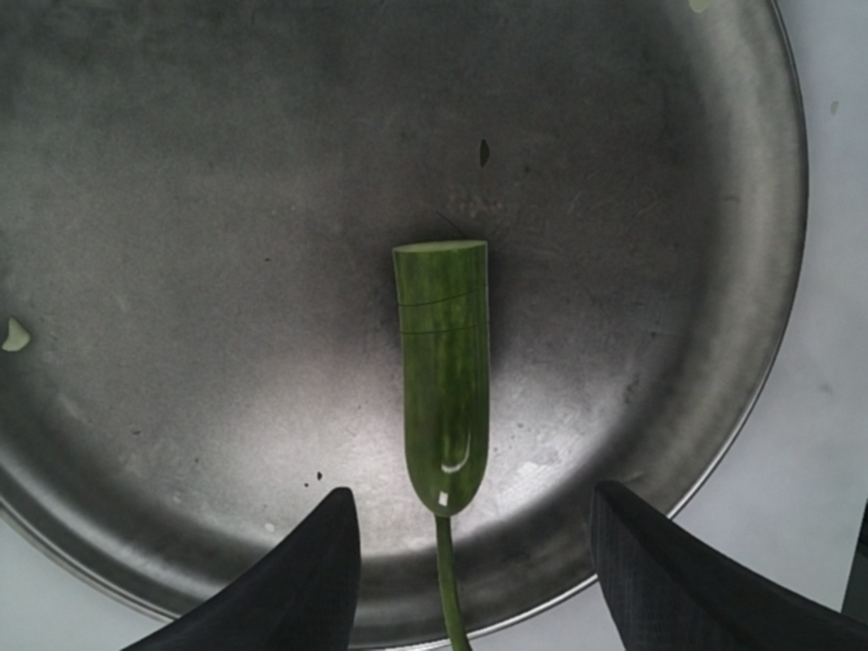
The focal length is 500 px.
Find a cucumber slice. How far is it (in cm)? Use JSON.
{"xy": [460, 260], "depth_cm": 12.9}
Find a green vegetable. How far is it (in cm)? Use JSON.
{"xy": [450, 486], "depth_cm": 13.8}
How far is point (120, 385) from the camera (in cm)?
15.8
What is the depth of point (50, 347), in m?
0.16
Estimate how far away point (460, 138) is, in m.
0.15
